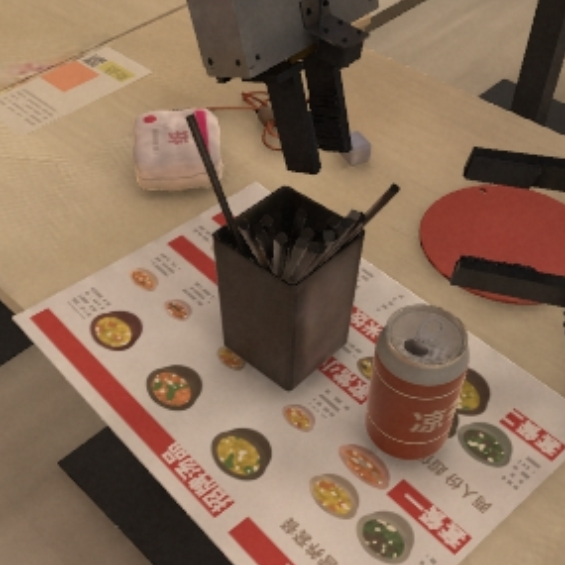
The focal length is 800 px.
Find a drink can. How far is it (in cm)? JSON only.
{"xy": [433, 361], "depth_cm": 54.1}
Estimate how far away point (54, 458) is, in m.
1.511
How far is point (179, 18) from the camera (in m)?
1.141
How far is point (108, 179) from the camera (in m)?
0.885
